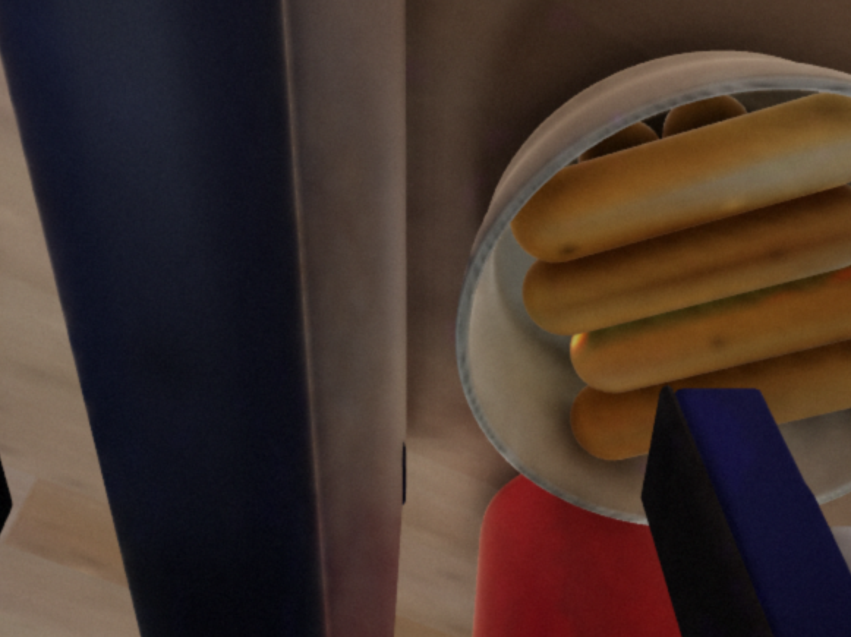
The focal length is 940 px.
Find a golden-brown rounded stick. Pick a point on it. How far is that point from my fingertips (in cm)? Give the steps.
Where the fingertips would meet: pixel (323, 446), depth ~ 11.6 cm
Golden-brown rounded stick: pixel (804, 128), depth ~ 17.9 cm
Forward = object depth - fingertip depth = 17.9 - 11.6 = 6.3 cm
Right of the fingertips ~ 8.7 cm
Down from the fingertips ~ -4.5 cm
Distance = sqrt(forward**2 + right**2 + down**2) = sqrt(6.3**2 + 8.7**2 + (-4.5)**2) = 11.6 cm
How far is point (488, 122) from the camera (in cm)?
22.3
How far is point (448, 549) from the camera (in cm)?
29.6
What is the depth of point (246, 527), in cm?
8.3
